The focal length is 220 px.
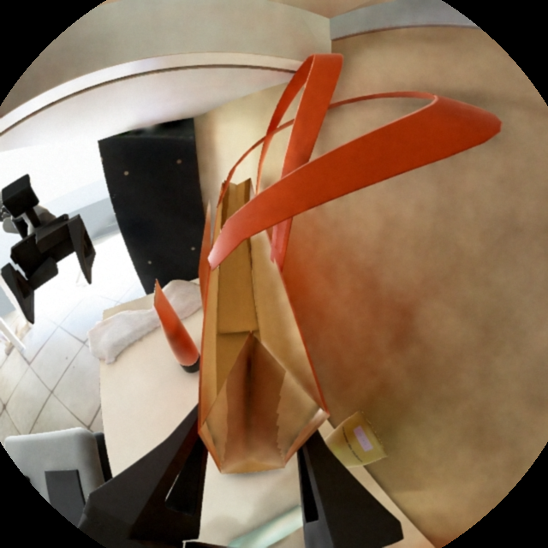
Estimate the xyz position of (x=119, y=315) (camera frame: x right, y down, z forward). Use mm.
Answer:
(-291, 78, 341)

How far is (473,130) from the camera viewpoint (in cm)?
2.4

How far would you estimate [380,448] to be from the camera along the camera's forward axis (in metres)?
0.092

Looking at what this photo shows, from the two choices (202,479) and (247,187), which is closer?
(202,479)

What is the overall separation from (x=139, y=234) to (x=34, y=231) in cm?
29.7

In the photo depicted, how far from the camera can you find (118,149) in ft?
1.059

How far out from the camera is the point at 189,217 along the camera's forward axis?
0.498m

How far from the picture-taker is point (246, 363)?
2.46 inches

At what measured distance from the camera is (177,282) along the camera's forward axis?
17.04 inches

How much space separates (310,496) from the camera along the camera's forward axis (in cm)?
6.2

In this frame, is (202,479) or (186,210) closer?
(202,479)

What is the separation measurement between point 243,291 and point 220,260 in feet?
0.644

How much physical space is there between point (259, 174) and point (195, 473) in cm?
18.1

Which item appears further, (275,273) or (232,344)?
(232,344)

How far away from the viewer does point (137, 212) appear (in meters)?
0.422

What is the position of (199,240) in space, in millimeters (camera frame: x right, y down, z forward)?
(-194, -87, 546)

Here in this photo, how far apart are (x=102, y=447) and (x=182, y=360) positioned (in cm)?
56.3

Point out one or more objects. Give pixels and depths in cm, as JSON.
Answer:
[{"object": "yellow cosmetic tube", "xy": [354, 434], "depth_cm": 11.7}, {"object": "paper gift bag", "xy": [264, 368], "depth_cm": 5.8}]
